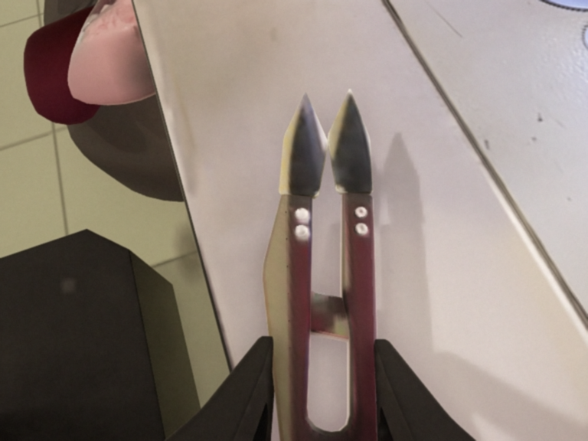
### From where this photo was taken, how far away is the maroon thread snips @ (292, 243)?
11.6 cm

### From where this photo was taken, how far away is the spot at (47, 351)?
64.7 cm

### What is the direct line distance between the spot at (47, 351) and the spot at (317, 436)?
67.8 cm

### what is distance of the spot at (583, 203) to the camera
14.4 cm

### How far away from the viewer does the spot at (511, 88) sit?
16.5 cm

